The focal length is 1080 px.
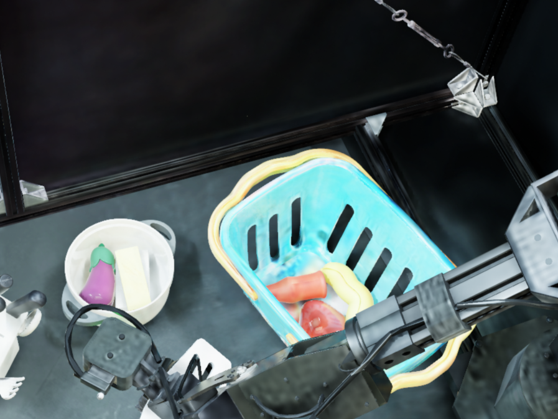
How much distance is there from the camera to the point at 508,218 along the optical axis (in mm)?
1312

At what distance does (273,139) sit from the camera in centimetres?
131.8

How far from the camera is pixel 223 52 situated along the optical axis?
3.800ft

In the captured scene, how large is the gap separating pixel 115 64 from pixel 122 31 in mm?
49

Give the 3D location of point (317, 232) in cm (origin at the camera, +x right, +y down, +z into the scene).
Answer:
(4.4, 2.6, 124.0)

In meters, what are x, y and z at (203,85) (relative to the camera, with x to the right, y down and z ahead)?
(-0.084, -0.138, 1.194)

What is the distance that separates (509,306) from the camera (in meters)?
0.794

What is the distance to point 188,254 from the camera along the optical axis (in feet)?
4.051

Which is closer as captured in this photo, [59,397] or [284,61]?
[59,397]

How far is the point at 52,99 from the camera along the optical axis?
43.89 inches

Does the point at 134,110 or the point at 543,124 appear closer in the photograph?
the point at 134,110

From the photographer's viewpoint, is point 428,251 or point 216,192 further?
point 216,192

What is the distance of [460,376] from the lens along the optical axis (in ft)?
3.778

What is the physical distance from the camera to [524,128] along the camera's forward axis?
1356 mm

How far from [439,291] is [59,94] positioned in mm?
498

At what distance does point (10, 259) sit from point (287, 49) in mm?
389

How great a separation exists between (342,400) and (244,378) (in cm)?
8.0
